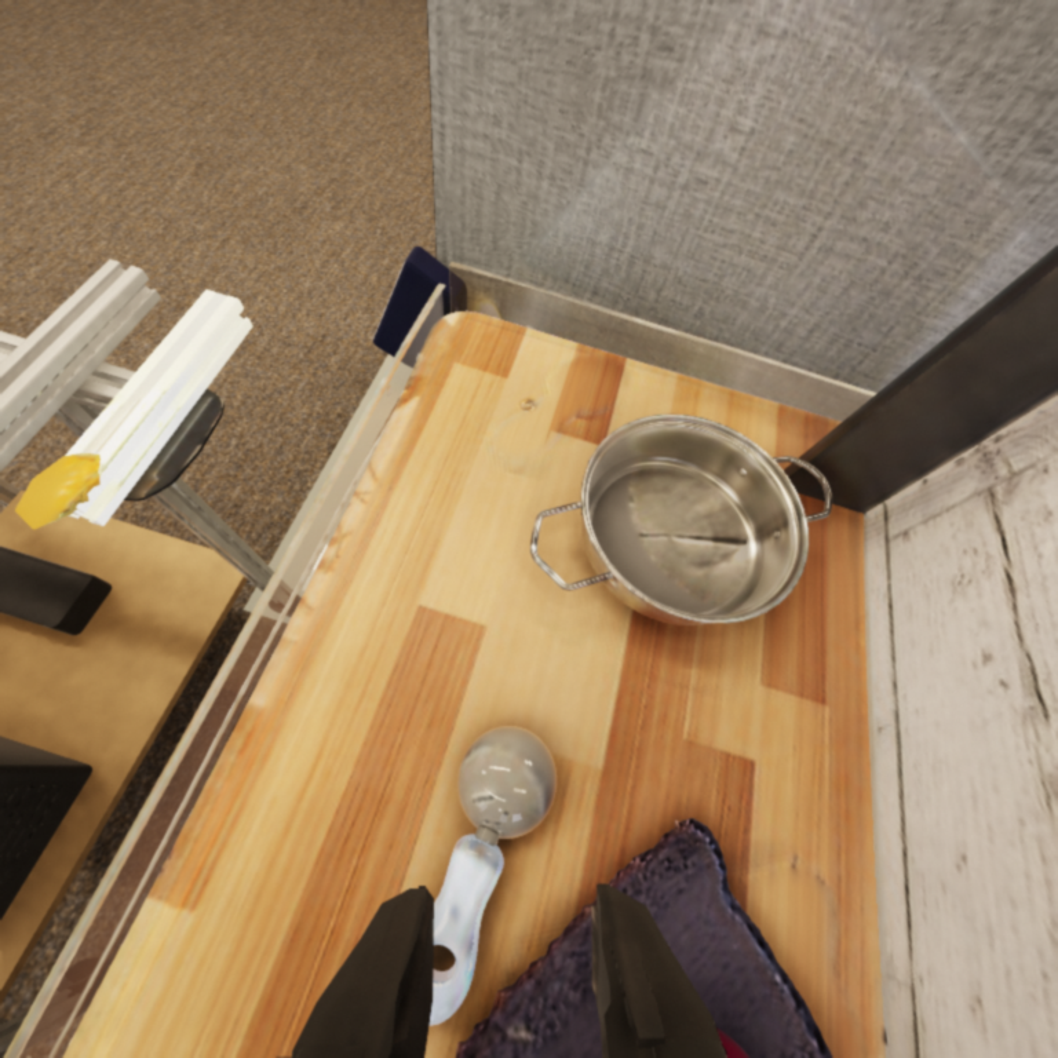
Q1. Give me the width of the metal pot, please. Reply in plain English.
A1. Probably around 0.098 m.

